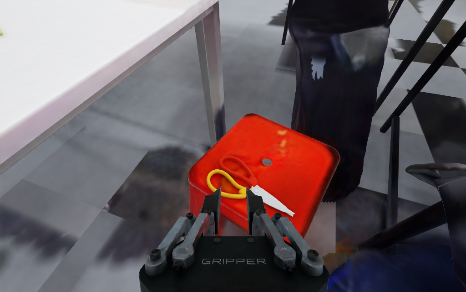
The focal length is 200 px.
Relative to where the hand is now, is the spot at pixel (292, 160) left or right?
Options: left | right
=> right
Looking down the gripper's axis, how far ahead of the tips is the spot at pixel (292, 160)?
Options: 0.242 m | 0.512 m | 1.083 m | 0.115 m
=> 0.242 m
From the wrist cam's point of view, where is the spot at pixel (460, 257) relative to the gripper's aim, horizontally and vertically?
Options: right 0.288 m, then down 0.101 m | right 0.288 m, then up 0.101 m | left 0.288 m, then up 0.101 m | left 0.288 m, then down 0.101 m
=> right 0.288 m, then down 0.101 m
